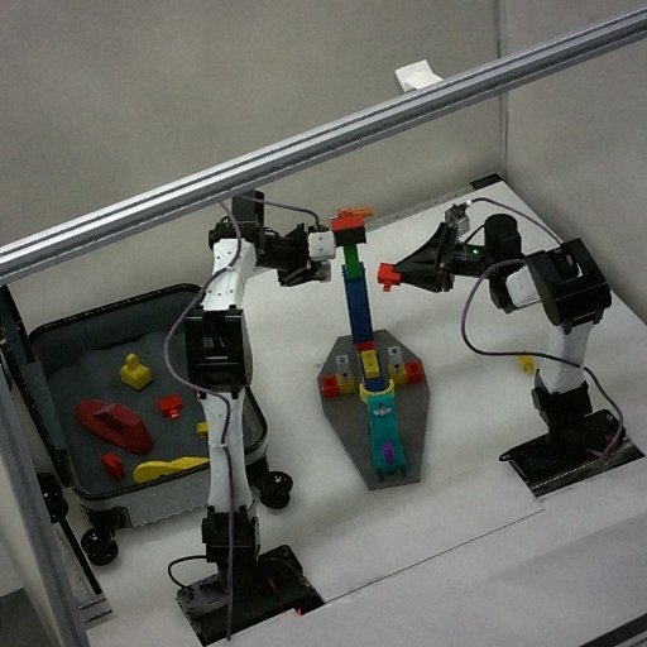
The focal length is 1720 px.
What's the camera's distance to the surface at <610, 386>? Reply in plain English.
I'd estimate 3.08 metres.
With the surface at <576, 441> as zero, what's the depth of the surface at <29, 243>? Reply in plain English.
-1.00 metres.
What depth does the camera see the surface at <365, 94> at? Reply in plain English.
I'd say 3.39 metres.
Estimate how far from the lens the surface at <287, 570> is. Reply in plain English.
Somewhere near 2.79 metres.
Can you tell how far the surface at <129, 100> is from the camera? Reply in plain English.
3.17 metres from the camera.
